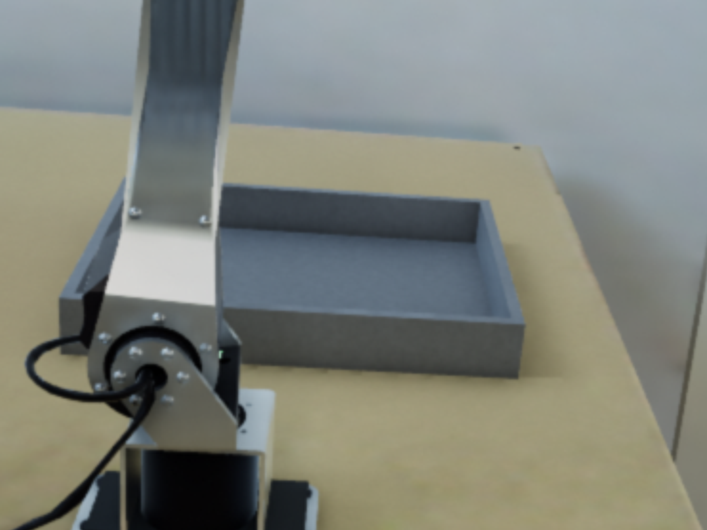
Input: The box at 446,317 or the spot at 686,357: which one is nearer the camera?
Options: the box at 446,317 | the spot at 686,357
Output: the box at 446,317
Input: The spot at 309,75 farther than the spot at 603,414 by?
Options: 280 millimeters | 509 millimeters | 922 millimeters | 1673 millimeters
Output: 509 millimeters
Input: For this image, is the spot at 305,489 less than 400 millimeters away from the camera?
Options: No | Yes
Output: No
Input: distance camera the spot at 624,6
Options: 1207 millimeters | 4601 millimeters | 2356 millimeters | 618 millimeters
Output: 1207 millimeters
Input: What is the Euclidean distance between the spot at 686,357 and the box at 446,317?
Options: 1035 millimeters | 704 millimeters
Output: 704 millimeters
